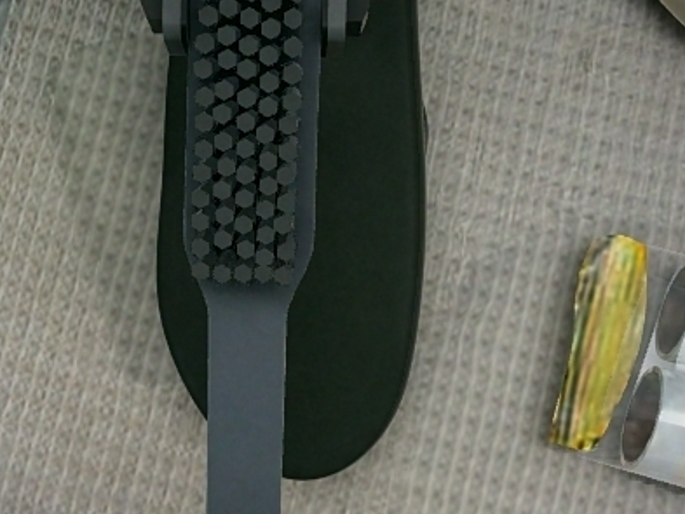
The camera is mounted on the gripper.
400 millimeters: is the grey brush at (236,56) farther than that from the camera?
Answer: no
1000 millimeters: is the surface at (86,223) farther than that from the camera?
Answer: no
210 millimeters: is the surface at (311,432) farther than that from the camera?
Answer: yes
